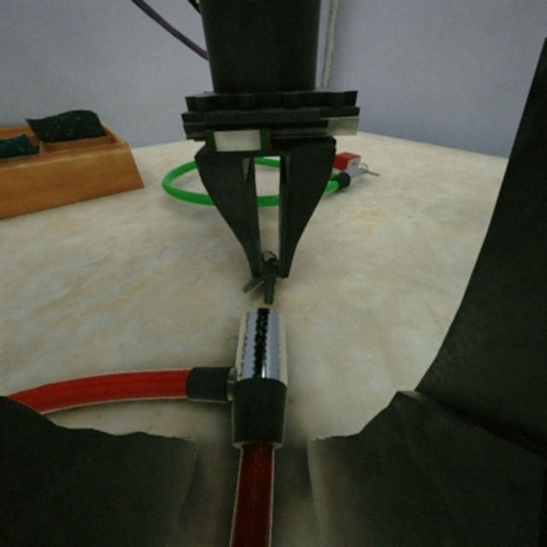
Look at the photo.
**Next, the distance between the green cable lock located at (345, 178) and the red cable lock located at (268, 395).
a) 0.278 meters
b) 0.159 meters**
a

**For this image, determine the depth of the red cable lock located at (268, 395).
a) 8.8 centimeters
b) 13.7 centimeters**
a

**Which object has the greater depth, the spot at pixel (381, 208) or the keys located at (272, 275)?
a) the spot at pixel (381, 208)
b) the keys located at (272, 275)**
a

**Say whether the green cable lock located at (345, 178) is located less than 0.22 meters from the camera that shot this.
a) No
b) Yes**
a

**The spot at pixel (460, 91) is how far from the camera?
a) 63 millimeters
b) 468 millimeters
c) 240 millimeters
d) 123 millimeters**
b

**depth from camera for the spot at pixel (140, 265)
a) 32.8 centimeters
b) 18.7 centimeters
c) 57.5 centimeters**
b

